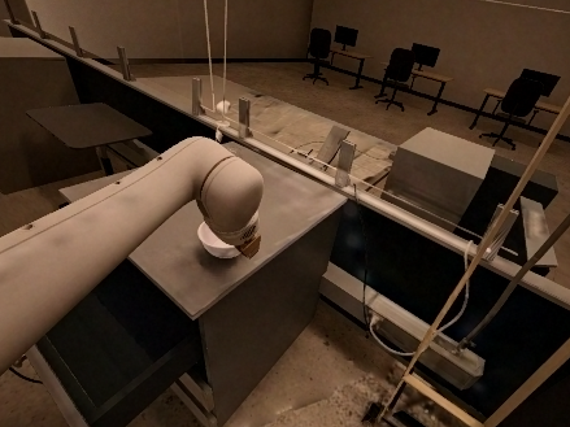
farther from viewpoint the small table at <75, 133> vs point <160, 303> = The small table at <75, 133>
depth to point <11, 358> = 23 centimetres
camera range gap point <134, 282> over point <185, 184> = 61 centimetres
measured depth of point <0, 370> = 23 centimetres
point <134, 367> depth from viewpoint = 75 centimetres
